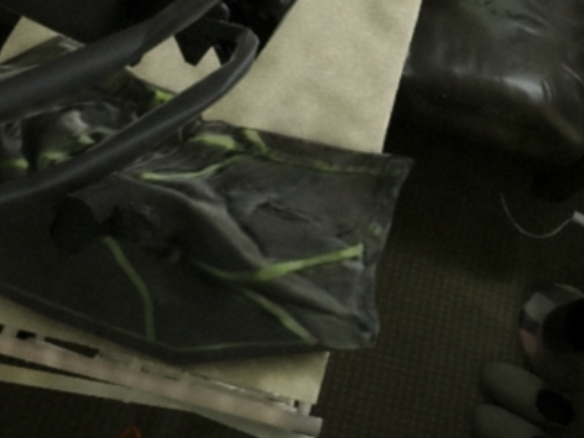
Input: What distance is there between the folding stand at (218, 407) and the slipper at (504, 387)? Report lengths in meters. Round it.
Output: Roughly 1.2 meters.
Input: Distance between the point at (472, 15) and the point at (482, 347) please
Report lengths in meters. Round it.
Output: Roughly 0.9 meters.
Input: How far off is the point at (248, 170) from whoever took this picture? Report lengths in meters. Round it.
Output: Roughly 0.5 meters.
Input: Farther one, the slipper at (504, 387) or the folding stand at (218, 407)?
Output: The slipper.
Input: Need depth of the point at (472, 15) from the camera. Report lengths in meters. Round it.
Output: Roughly 1.3 meters.
